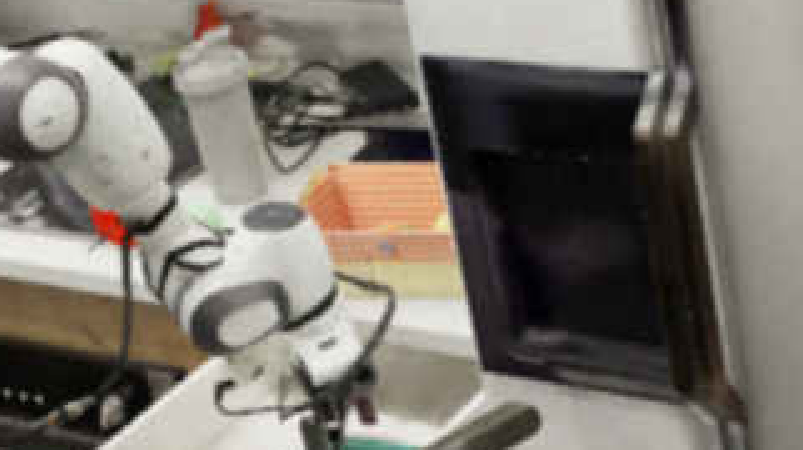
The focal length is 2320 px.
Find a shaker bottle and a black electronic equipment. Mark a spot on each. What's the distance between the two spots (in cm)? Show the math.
Shaker bottle: pixel (211, 126), depth ≈ 298.5 cm
Black electronic equipment: pixel (368, 93), depth ≈ 323.7 cm
Difference in the image plane ≈ 20.1 cm
Depth difference = 323.7 − 298.5 = 25.2 cm
Total distance = √(difference in the image plane² + depth difference²) = √(20.1² + 25.2²) = 32.2 cm
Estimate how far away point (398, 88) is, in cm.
323.2
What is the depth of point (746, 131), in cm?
207.5
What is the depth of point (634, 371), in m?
2.29
